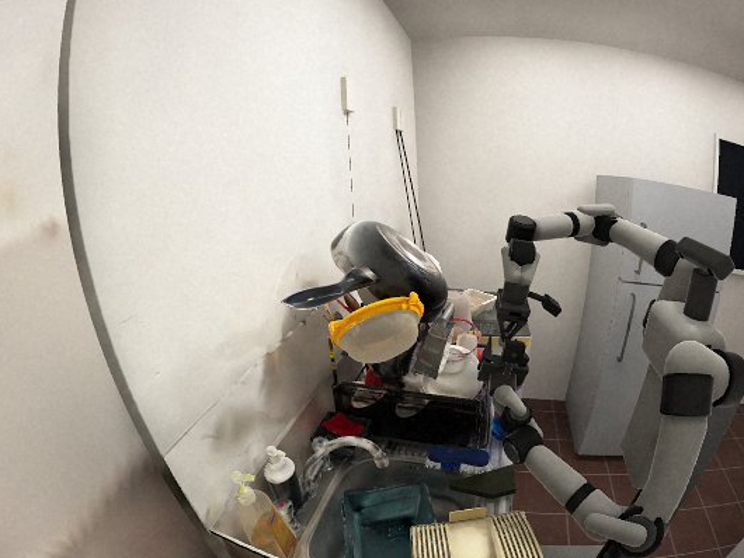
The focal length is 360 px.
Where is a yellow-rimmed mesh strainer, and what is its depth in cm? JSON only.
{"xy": [389, 332], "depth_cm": 59.8}
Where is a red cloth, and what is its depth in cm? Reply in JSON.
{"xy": [341, 425], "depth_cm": 90.8}
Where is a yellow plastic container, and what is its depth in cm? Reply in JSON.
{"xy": [475, 543], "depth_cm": 59.4}
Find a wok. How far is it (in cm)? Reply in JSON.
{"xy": [360, 246], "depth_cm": 67.6}
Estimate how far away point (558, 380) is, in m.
2.363
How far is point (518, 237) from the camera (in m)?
0.730
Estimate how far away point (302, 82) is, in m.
0.718
